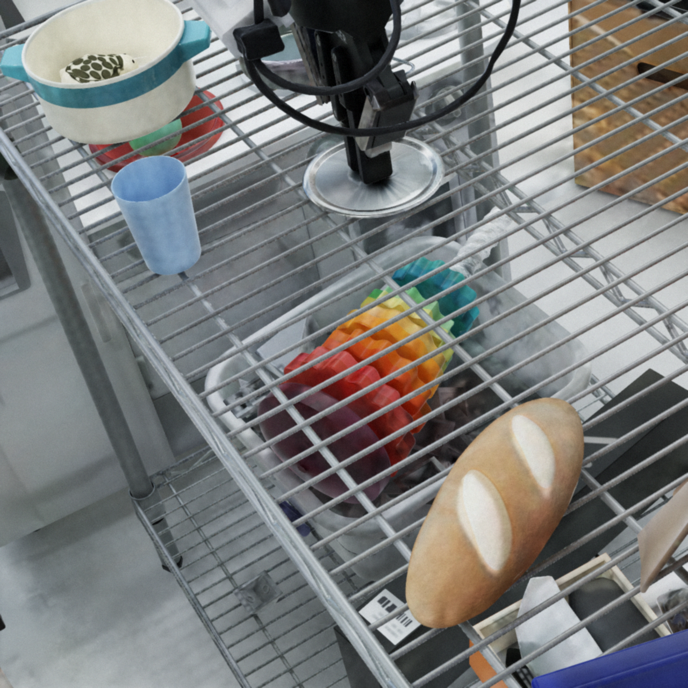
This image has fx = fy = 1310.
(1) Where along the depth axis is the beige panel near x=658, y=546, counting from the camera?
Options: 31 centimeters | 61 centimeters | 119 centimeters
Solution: 61 centimeters
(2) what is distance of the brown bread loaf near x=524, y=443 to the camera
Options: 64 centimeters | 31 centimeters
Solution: 64 centimeters
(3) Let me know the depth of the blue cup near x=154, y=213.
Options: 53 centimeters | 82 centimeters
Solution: 82 centimeters
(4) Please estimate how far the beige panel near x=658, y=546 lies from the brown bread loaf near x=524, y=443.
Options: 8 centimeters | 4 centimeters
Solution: 8 centimeters
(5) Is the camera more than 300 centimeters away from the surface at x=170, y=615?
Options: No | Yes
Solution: No
